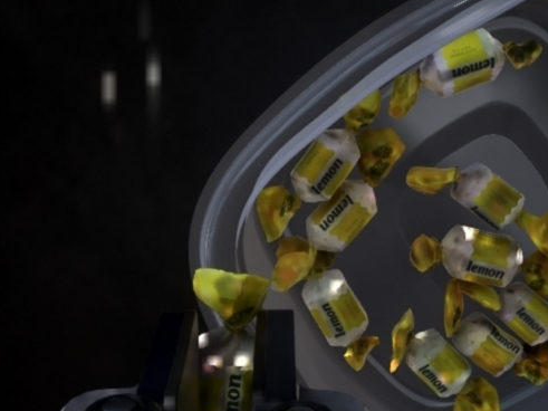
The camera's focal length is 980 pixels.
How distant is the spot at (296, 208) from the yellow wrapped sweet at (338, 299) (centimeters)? around 3.3 centimeters
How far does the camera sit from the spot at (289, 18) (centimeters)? around 30.3 centimeters
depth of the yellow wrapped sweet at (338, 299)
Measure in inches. around 12.5 inches
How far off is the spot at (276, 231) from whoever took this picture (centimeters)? around 30.7 centimeters
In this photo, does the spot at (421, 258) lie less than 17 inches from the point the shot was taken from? yes
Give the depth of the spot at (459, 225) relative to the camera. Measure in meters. around 0.327 meters
